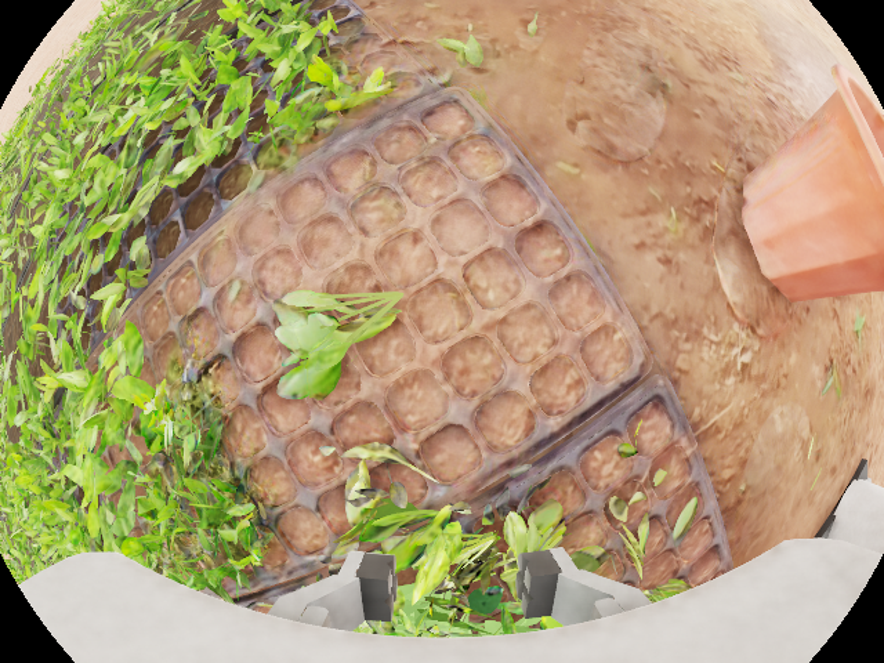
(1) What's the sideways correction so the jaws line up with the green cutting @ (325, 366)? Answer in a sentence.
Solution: I need to move sideways to line up with the green cutting @ (325, 366), and the move is 3.1 in to the left.
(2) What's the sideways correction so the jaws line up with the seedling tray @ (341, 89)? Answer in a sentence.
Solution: I need to move sideways to line up with the seedling tray @ (341, 89), and the move is 3.2 in to the left.
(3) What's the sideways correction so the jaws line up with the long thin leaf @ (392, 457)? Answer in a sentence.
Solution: I need to move sideways to line up with the long thin leaf @ (392, 457), and the move is 1.4 in to the left.
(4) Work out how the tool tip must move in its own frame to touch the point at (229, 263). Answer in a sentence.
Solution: In the end effector's own frame, reaching the point at (229, 263) takes a move of 6.7 in to the left, 5.6 in up and 4.7 in forward.
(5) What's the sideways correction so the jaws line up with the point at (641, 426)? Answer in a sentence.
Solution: I need to move sideways to line up with the point at (641, 426), and the move is 5.4 in to the right.
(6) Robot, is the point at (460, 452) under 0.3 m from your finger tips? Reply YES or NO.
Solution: YES
